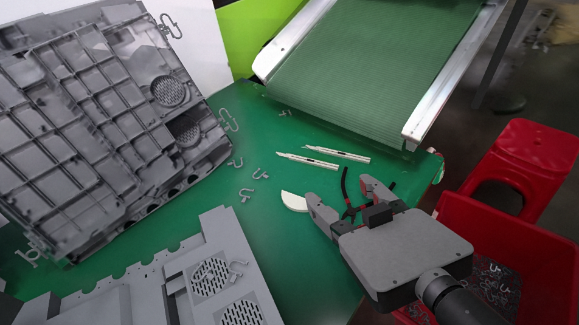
depth from camera for the utility knife @ (334, 166)
Estimated at 0.667 metres.
How far are the red plastic stool @ (543, 152) and the leaning panel @ (118, 15) from each other?
That's roughly 1.413 metres.
How far from the camera would you say the spot at (563, 243) is?
It's roughly 1.000 metres from the lens.
How far apart, point to point, are the large grey molded panel @ (100, 131) and the utility knife @ (334, 166)?
Somewhere around 0.492 metres.
Check whether the distance from the camera to the large grey molded panel @ (100, 131) exceeds 0.8 metres.
No
Is the red plastic stool @ (543, 152) out past 0.7 metres from the camera?
Yes
what depth is the spot at (135, 284) at
Approximately 0.492 metres.
Where along the depth axis is the leaning panel @ (118, 15), counting from the camera?
Estimated at 0.563 metres.
